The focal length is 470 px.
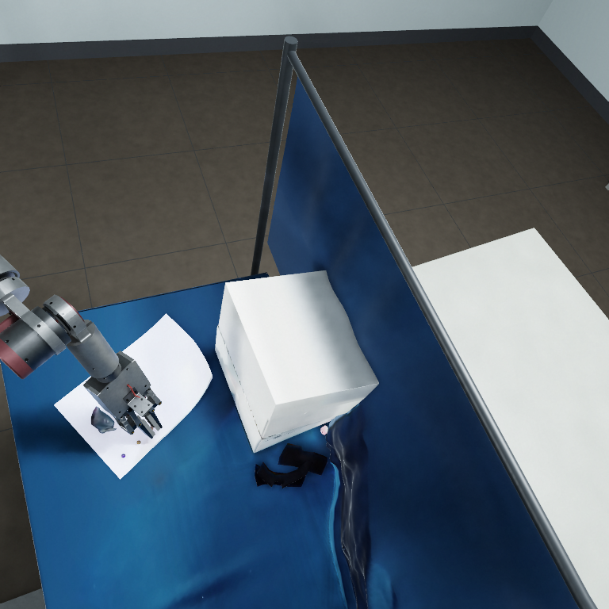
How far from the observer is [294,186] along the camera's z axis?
3.240 feet

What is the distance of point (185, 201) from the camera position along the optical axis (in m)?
2.213

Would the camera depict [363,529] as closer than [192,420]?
Yes

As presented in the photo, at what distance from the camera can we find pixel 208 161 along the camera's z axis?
7.765 feet

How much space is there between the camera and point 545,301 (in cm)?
133.4

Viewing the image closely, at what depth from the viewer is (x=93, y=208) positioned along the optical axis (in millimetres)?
2097

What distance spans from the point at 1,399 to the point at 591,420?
1834mm

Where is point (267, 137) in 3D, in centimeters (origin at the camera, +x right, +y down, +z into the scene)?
(-20.0, -90.3, 253.0)

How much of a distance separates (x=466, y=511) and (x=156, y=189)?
2004 mm

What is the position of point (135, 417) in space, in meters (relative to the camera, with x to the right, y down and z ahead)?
(-0.308, 0.207, 0.856)

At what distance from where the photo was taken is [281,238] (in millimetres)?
1133

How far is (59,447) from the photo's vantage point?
912 millimetres

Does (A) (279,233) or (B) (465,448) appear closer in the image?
(B) (465,448)

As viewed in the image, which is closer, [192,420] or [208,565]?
[208,565]

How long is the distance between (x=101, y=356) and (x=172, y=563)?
41.8 centimetres

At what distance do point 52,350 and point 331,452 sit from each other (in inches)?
22.79

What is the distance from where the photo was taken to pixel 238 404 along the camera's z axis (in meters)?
0.985
